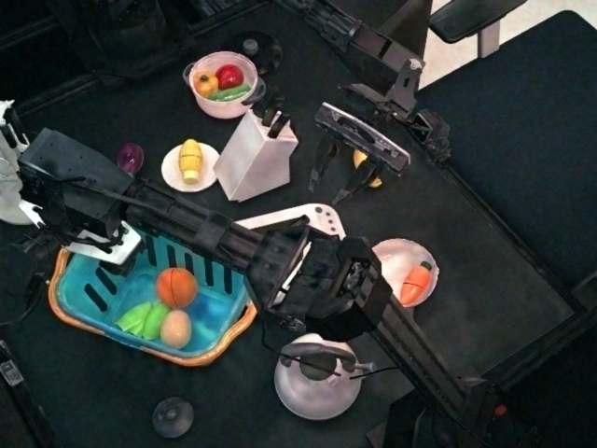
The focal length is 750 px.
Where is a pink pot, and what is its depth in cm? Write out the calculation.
Pixel: (219, 106)
Edges: (208, 55), (243, 113)
Size in the image = √((243 - 208)² + (113 - 55)²) = 68 px
True size ≈ 12.3 cm
Depth = focal length · true size / size in the image = 750 · 12.3 / 68 = 135.7 cm
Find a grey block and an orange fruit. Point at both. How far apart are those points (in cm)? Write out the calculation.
Grey block: at (248, 159), depth ≈ 116.0 cm
Orange fruit: at (188, 291), depth ≈ 109.0 cm
Gap in the image plane ≈ 21.4 cm
Depth gap = 116.0 - 109.0 = 7.0 cm
Distance = √(gap in the image plane² + depth gap²) = √(21.4² + 7.0²) = 22.5 cm
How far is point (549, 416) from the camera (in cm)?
106.6
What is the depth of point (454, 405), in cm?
84.0
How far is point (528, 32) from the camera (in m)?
1.777
